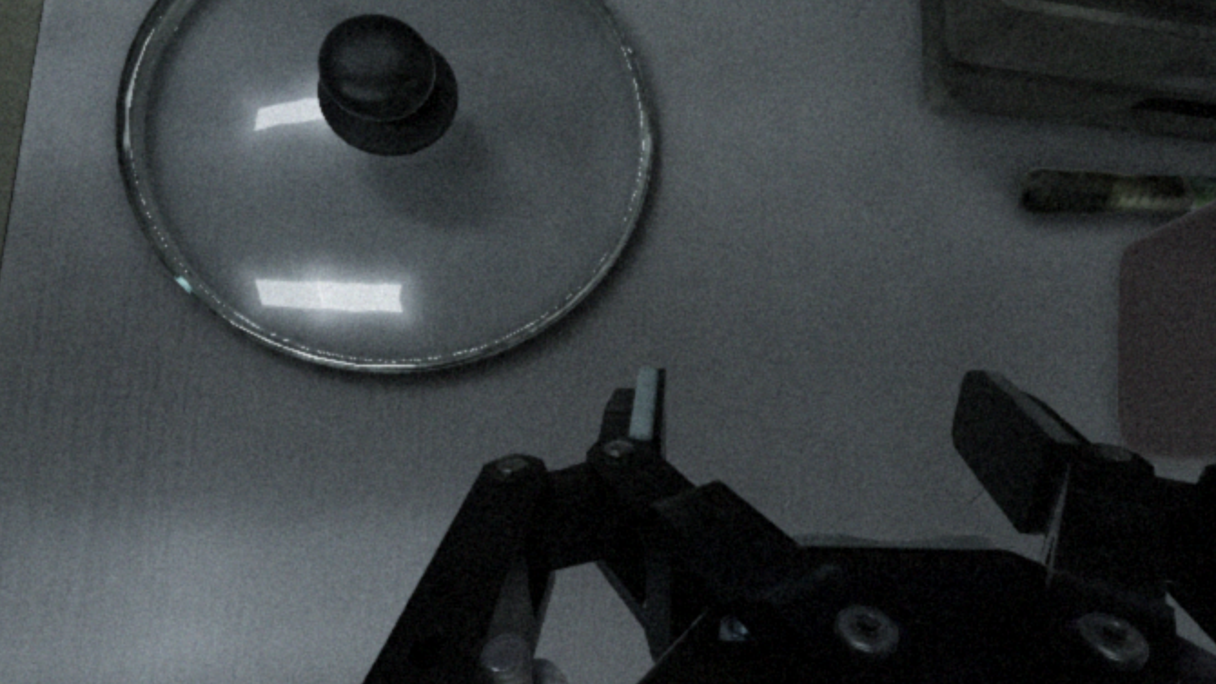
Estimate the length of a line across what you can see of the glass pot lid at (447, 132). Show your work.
Physical size ≈ 24.4 cm
Endpoints: (114, 132), (653, 132)
Size in pixels = 653 - 114 = 539 px
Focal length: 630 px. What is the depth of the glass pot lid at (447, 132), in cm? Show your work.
Distance = focal length · physical size / size in pixels = 630 · 24.4 / 539 = 28.5 cm
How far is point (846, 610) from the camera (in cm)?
6.9
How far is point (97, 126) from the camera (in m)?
0.293
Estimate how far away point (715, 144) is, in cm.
33.9
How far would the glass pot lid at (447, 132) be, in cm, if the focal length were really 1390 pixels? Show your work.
Distance = focal length · physical size / size in pixels = 1390 · 24.4 / 539 = 62.9 cm
